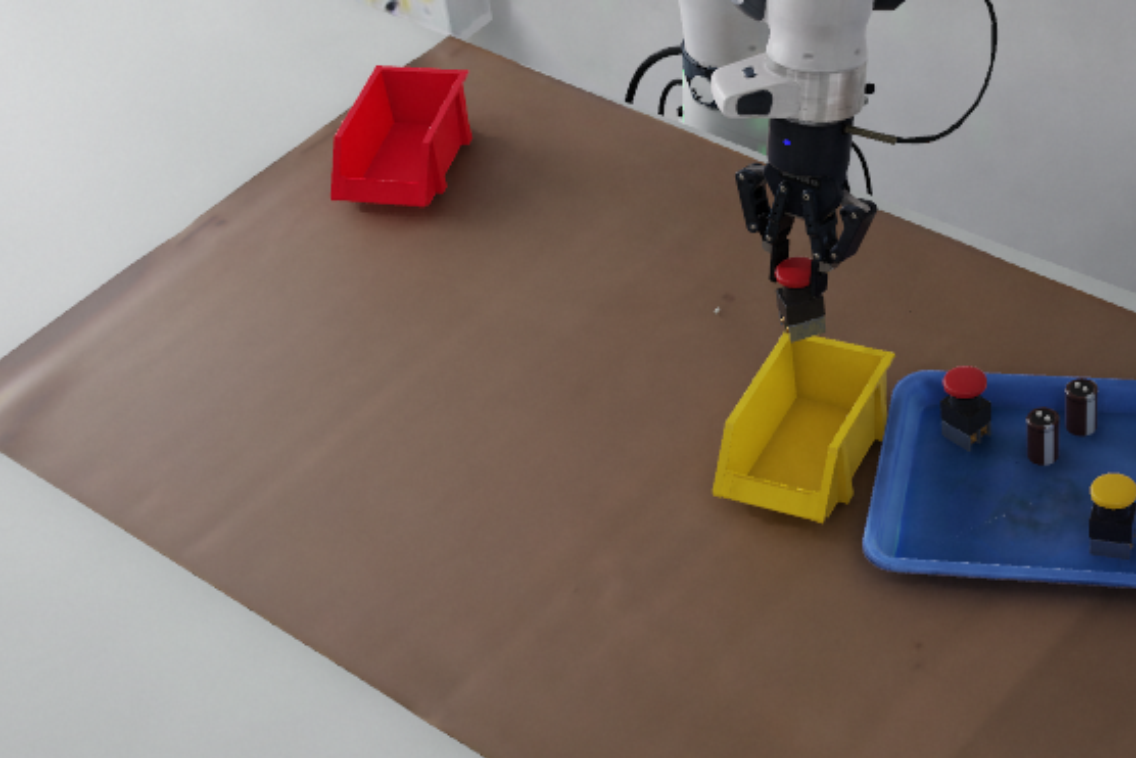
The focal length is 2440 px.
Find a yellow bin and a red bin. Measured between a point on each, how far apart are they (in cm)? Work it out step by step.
Yellow bin: pixel (795, 442), depth: about 231.9 cm
Red bin: pixel (430, 127), depth: about 266.0 cm
Gap in the image plane: about 50.4 cm
Depth gap = 266.0 - 231.9 = 34.1 cm
Straight-line distance = sqrt(gap in the image plane^2 + depth gap^2) = sqrt(50.4^2 + 34.1^2) = 60.9 cm
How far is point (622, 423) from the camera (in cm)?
237.8
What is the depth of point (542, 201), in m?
2.66
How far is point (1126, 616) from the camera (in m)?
2.11
